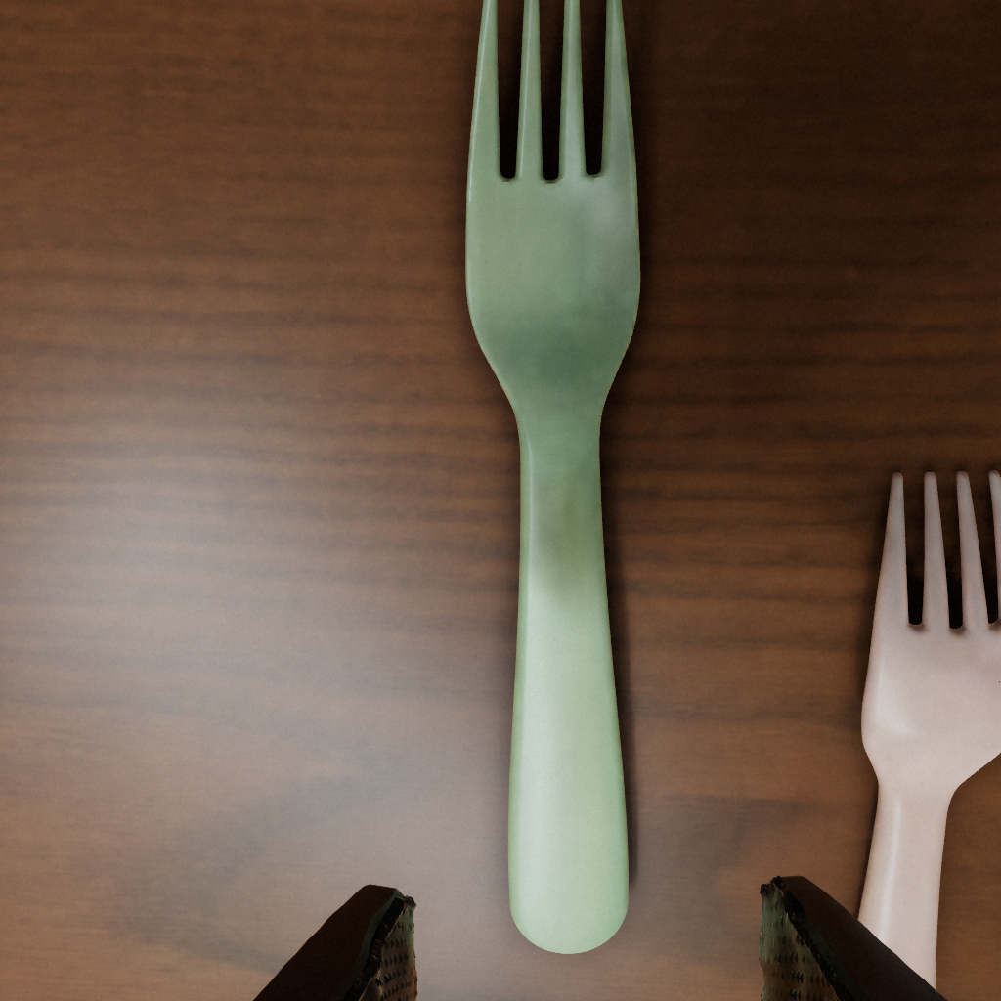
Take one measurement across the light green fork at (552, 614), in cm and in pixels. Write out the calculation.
True size ~ 13.4 cm
Opposite edges: (552, 179), (552, 951)
Size in pixels = 951 - 179 = 772 px
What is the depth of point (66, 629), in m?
0.153
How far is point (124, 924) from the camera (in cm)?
17.1
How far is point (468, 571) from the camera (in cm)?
14.8
